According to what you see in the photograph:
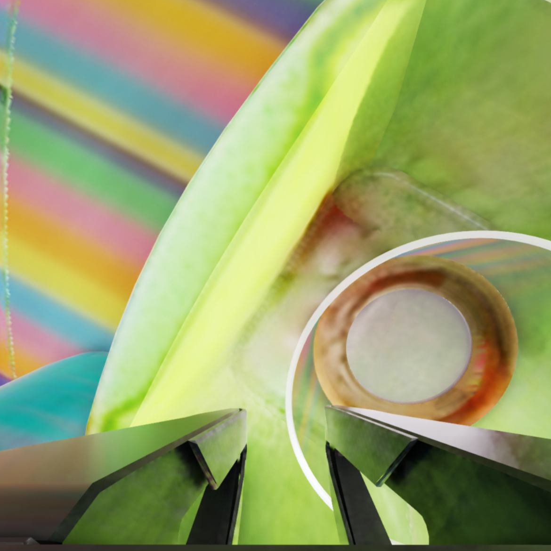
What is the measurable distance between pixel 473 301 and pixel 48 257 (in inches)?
8.56

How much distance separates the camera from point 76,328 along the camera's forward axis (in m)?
0.17

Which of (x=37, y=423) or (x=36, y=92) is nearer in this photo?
(x=37, y=423)

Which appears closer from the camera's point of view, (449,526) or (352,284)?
(449,526)

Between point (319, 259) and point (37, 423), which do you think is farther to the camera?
point (319, 259)

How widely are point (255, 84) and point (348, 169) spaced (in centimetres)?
6.0

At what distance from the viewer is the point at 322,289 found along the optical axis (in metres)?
0.15

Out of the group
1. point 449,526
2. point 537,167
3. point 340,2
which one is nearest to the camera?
point 449,526

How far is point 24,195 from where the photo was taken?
161 millimetres

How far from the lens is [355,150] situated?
11.6 centimetres

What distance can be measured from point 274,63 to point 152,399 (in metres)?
0.09

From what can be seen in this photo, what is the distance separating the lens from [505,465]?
25mm

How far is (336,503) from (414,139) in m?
0.12

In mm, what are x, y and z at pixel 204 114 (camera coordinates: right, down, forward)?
(-34, -76, 145)

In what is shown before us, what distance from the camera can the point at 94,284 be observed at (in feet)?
0.53

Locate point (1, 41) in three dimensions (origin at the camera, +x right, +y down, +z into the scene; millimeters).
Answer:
(-136, -116, 152)

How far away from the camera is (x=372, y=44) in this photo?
0.07 m

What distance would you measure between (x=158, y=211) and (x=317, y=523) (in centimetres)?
15.9

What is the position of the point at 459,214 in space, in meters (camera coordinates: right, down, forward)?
(0.082, -0.027, 0.135)

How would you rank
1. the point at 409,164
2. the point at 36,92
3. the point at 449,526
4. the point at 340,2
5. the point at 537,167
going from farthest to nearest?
the point at 36,92
the point at 409,164
the point at 537,167
the point at 340,2
the point at 449,526

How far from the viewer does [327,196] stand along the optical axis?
0.13 metres

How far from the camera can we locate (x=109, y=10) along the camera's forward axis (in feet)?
0.47

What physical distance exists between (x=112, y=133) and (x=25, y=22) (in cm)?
6.6
